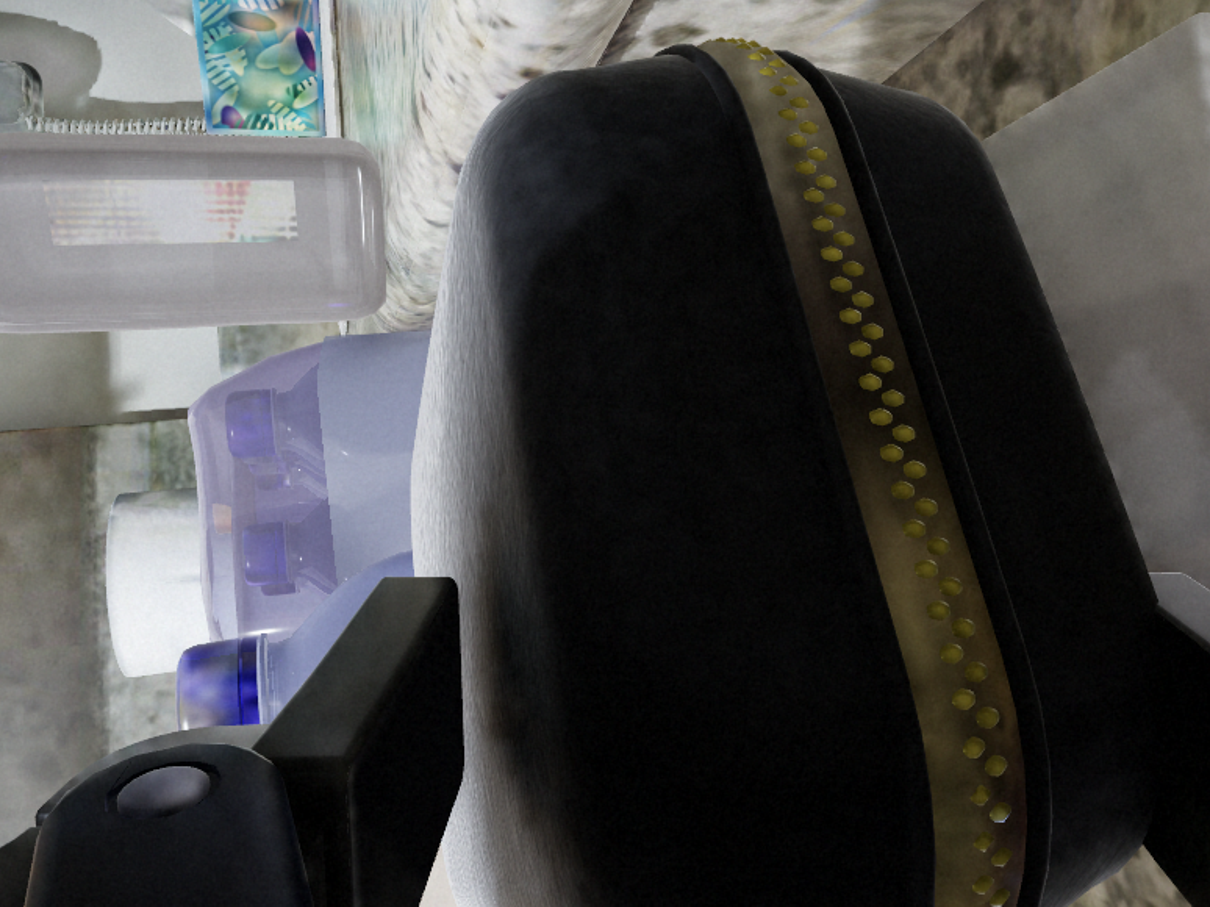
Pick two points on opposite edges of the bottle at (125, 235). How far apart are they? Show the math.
Actual span ≈ 6.8 cm
Edges: (125, 134), (125, 331)
Apparent span = 331 − 134 = 197 px
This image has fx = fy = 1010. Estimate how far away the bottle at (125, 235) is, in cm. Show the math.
Depth = focal length × actual span / apparent span = 1010 × 6.8 / 197 = 34.9 cm
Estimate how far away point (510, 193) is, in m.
0.09
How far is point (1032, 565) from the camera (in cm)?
8.4
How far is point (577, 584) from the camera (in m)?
0.08
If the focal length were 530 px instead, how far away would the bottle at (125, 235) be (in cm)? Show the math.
Depth = focal length × actual span / apparent span = 530 × 6.8 / 197 = 18.3 cm
